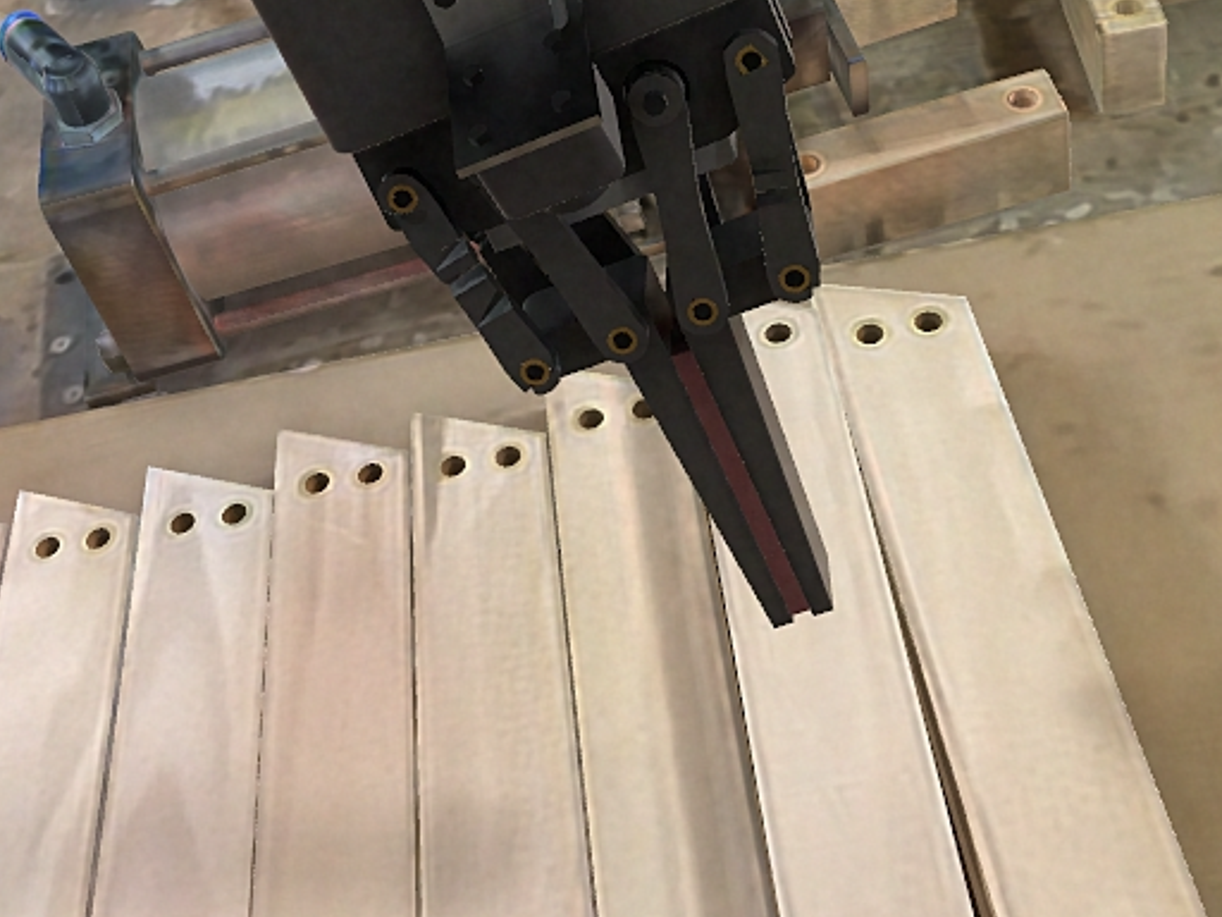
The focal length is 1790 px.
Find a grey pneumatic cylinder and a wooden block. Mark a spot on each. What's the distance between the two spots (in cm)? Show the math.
Grey pneumatic cylinder: pixel (182, 144), depth ~ 60.4 cm
Wooden block: pixel (996, 122), depth ~ 60.0 cm
Gap in the image plane ~ 27.4 cm
Depth gap = 60.4 - 60.0 = 0.4 cm
Total distance = sqrt(gap in the image plane**2 + depth gap**2) = sqrt(27.4**2 + 0.4**2) = 27.4 cm
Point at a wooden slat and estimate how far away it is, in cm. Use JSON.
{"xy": [1, 884], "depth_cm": 48.5}
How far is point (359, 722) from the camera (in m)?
0.497
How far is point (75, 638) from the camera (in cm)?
54.1
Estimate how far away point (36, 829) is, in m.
0.495
